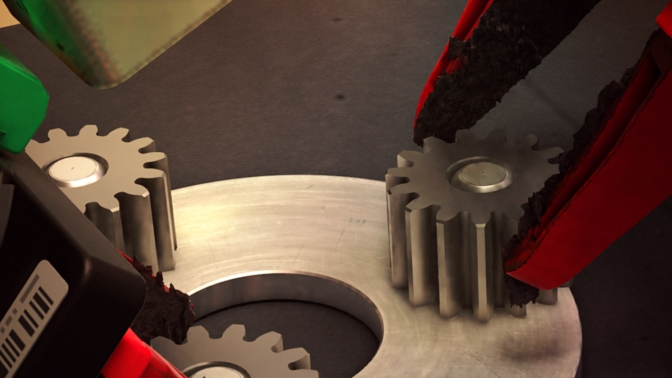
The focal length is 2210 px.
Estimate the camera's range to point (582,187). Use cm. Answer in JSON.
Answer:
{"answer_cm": 44.3}
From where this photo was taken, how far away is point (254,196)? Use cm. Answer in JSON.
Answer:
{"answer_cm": 53.5}
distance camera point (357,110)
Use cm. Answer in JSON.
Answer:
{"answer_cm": 58.7}
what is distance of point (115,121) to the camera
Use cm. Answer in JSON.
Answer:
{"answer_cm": 59.0}
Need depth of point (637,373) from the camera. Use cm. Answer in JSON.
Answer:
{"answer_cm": 47.9}
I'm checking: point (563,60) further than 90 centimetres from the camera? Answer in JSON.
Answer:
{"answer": false}
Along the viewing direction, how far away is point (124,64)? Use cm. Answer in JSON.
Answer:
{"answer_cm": 36.0}
